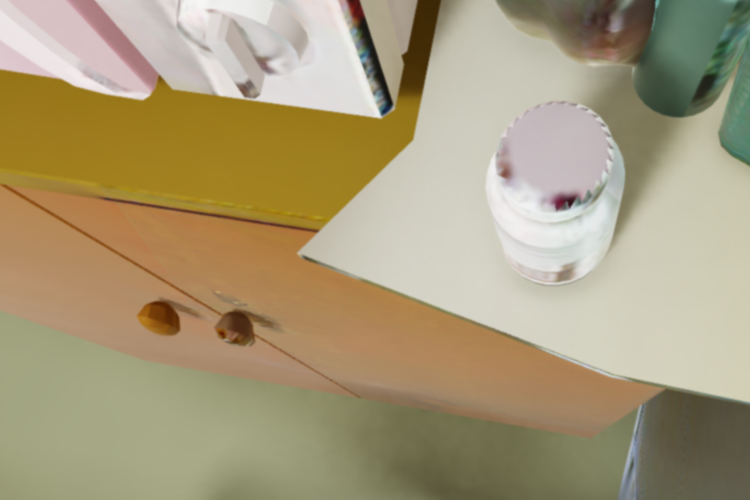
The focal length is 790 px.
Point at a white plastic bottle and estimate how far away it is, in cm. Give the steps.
Position in the image: (576, 189)
Edge pixels: (486, 176), (619, 208)
Apparent span = √((619 - 486)² + (208 - 176)²) = 137 px
Physical span ≈ 4.7 cm
Distance = focal length × physical span / apparent span = 790 × 4.7 / 137 = 27.1 cm
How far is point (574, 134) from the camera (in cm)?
25.1
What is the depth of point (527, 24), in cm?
32.5
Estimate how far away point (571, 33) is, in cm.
30.7
